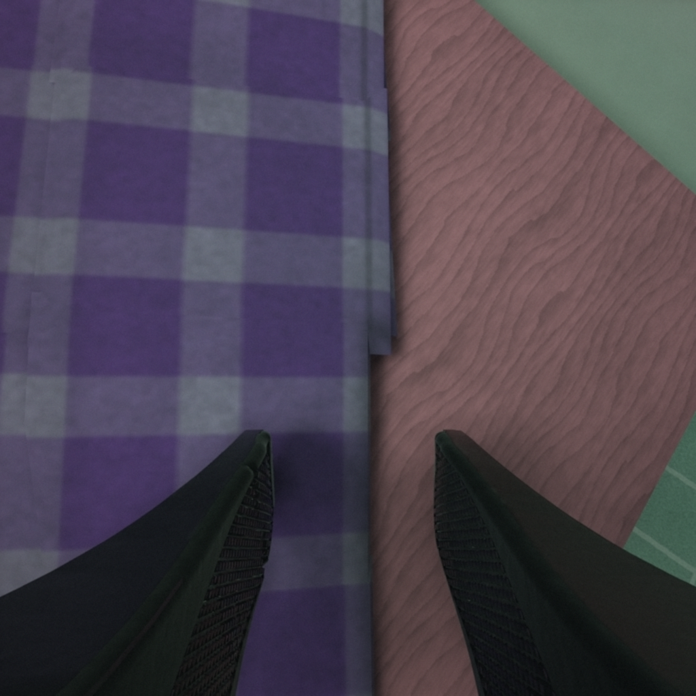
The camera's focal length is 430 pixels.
How far from the surface at (321, 336) is the surface at (512, 362)? Measure in centimeters. Just the number.
Answer: 6.1
Work out how far the surface at (160, 72) is from the camera's viewpoint. Measure in centimeters. Just the number.
Answer: 11.6
What margin of depth does the surface at (512, 362) have over the surface at (76, 396)? Measure in centimeters. Just the number.
Answer: 3.0
How far from the camera would you say the surface at (13, 60) is? Measure in centimeters. Just the number.
Answer: 11.2
Where along the depth axis is the surface at (321, 336), counting from the camera? Measure in centimeters. Just the number.
Answer: 11.4
